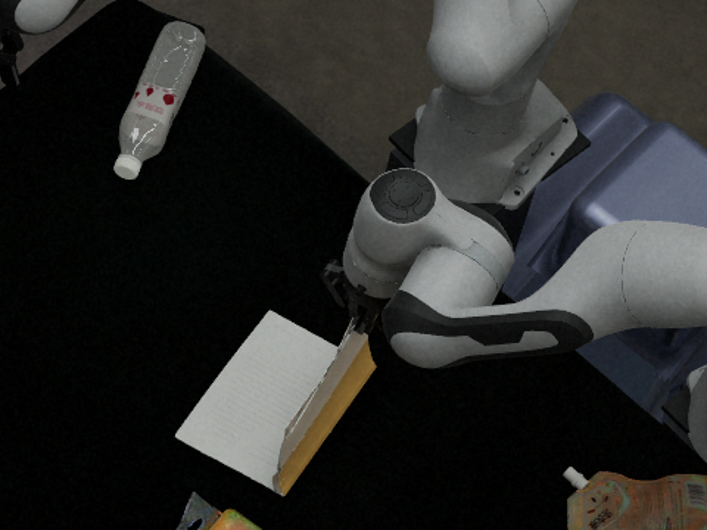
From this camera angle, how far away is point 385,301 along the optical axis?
10.791 feet

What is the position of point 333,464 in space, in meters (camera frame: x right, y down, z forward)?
(-0.024, 0.240, 3.501)

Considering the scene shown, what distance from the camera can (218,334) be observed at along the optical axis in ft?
11.718

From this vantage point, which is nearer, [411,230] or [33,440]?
[411,230]

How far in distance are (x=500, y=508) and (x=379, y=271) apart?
1.411 ft

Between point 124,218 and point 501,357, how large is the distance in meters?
0.721

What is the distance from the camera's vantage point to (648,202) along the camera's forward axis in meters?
3.710

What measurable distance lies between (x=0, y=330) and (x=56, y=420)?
0.458 ft

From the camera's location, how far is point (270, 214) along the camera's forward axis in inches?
144.42

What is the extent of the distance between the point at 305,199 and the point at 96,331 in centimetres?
33.0

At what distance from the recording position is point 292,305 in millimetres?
3605

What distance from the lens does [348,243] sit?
3.236 meters

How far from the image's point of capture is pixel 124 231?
11.908 ft

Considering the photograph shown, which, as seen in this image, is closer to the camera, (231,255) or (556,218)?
(231,255)

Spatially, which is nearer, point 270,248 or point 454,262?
point 454,262

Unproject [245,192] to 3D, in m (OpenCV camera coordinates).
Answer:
(-0.137, -0.092, 3.680)

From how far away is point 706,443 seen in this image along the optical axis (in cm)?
354.9
